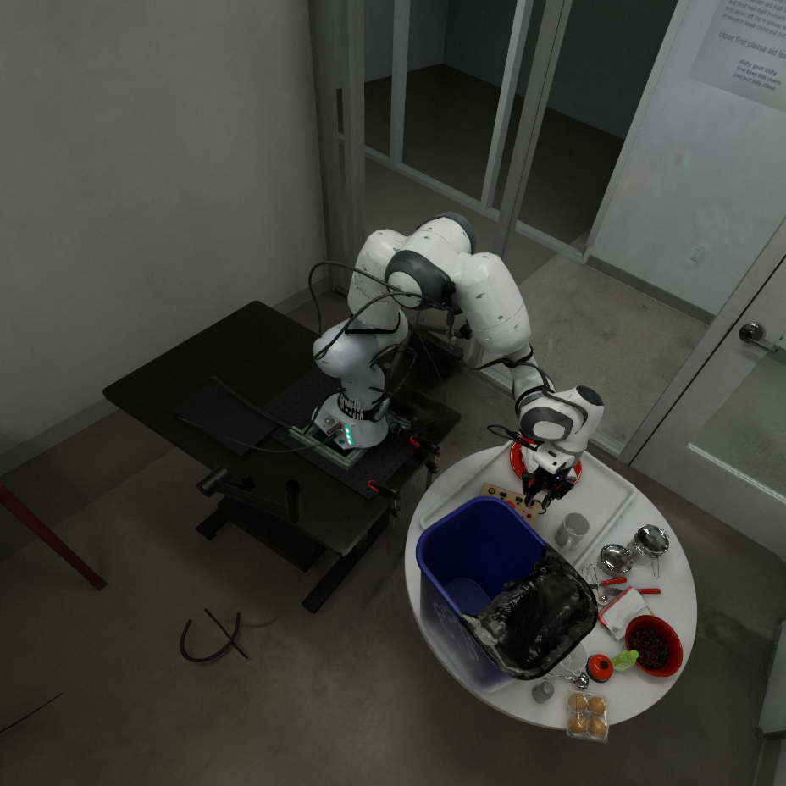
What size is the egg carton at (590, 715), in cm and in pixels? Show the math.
Physical size: about 10.1 cm
Edges: (565, 715), (607, 715)
Size in pixels = 607 - 565 = 42 px
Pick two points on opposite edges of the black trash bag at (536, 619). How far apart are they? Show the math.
Physical size: about 18.7 cm
Edges: (504, 582), (568, 655)
Size in pixels = sqrt((568 - 504)^2 + (655 - 582)^2) = 97 px
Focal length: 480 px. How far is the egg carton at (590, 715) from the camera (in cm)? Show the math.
Distance = focal length * physical size / size in pixels = 480 * 10.1 / 42 = 115.4 cm
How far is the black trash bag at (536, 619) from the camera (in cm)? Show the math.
Distance = focal length * physical size / size in pixels = 480 * 18.7 / 97 = 92.5 cm
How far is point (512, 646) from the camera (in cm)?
93.5
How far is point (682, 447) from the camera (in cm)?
243.0
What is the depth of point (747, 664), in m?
2.142
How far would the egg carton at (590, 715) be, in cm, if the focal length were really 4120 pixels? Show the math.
Distance = focal length * physical size / size in pixels = 4120 * 10.1 / 42 = 990.8 cm
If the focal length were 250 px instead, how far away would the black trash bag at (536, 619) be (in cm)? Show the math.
Distance = focal length * physical size / size in pixels = 250 * 18.7 / 97 = 48.2 cm
